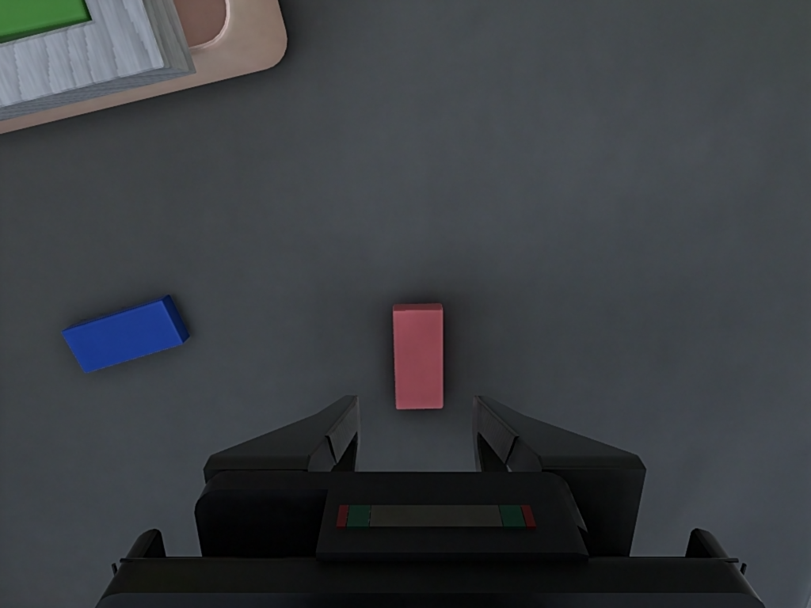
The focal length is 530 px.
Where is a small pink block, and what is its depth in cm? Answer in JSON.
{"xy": [414, 340], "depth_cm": 20.3}
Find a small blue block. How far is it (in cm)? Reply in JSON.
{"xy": [98, 343], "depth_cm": 20.3}
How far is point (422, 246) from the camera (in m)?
0.198
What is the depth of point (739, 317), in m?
0.209
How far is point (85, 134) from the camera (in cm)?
18.4
